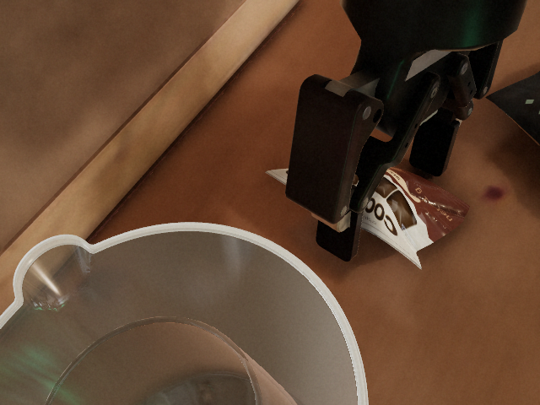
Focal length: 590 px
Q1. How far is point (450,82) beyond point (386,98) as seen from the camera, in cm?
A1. 3.7

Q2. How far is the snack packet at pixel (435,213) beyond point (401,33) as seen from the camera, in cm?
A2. 9.7

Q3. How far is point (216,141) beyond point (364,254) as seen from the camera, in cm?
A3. 7.1

